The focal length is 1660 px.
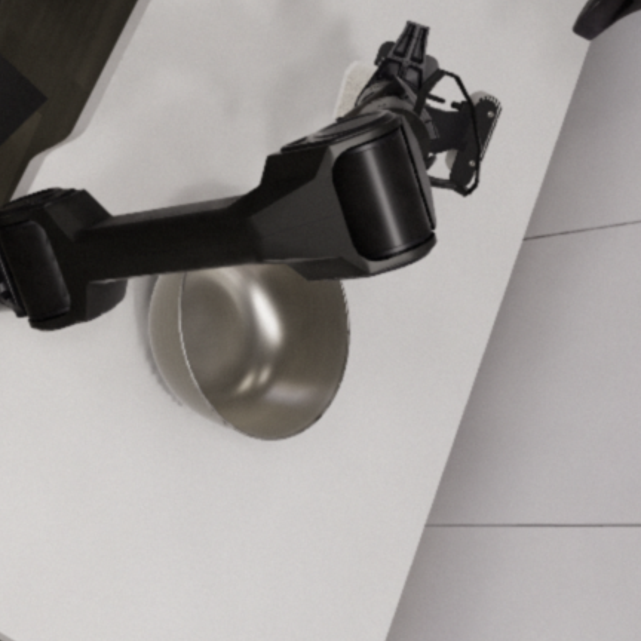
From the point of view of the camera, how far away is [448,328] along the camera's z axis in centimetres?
184.9

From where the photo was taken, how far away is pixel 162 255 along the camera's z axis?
1.14m

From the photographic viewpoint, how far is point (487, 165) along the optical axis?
75.74 inches

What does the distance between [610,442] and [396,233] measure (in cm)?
78.2

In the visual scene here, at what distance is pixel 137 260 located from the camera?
3.783 ft

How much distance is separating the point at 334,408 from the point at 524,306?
388 mm

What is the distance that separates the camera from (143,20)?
1.57 metres

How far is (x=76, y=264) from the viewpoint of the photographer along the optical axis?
119.6cm

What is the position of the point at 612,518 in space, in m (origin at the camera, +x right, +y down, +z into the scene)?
(0.301, 0.205, 1.727)

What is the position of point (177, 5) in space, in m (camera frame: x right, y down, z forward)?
(-0.138, -0.303, 1.598)

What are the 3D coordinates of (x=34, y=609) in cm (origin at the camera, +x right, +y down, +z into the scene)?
(-24.5, 24.8, 141.9)

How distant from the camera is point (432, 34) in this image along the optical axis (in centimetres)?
187.3

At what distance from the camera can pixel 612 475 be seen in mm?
1760

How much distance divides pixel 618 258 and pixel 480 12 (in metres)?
0.33

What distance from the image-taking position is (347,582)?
1.70 meters
